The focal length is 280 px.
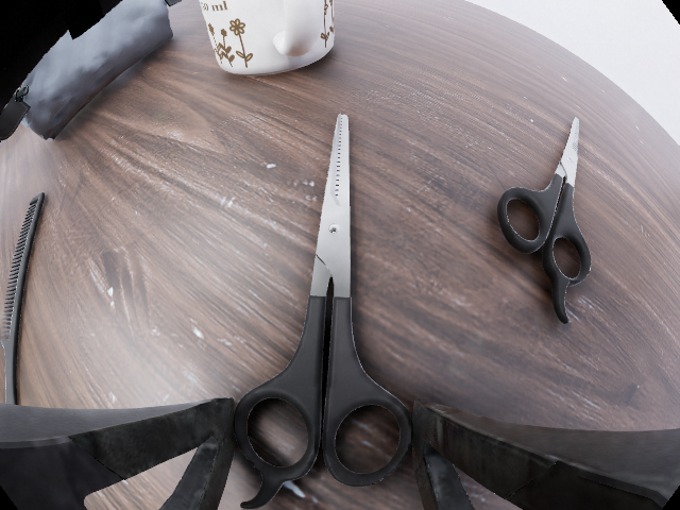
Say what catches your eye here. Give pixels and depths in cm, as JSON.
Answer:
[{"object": "black comb", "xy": [22, 270], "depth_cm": 9.2}, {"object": "black handled scissors", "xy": [547, 236], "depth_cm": 9.9}]

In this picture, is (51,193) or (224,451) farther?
(51,193)

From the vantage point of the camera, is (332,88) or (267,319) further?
(332,88)

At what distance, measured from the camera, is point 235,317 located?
3.59 inches

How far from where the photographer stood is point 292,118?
13.2cm

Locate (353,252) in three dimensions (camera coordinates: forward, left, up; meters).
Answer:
(0.101, -0.005, 0.001)

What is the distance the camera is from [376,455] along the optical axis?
0.238 feet

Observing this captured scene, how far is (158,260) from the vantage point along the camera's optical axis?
100 mm

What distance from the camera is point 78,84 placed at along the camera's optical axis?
0.125m

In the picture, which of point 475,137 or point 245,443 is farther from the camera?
point 475,137

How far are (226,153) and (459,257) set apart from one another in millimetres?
113

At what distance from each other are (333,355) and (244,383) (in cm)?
3.1

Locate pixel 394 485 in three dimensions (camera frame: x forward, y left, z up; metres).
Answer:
(0.068, -0.017, -0.073)

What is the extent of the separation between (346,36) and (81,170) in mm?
218

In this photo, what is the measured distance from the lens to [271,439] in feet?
0.245

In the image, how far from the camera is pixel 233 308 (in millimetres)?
92

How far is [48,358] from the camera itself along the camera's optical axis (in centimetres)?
7.8

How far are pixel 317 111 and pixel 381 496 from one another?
0.551ft
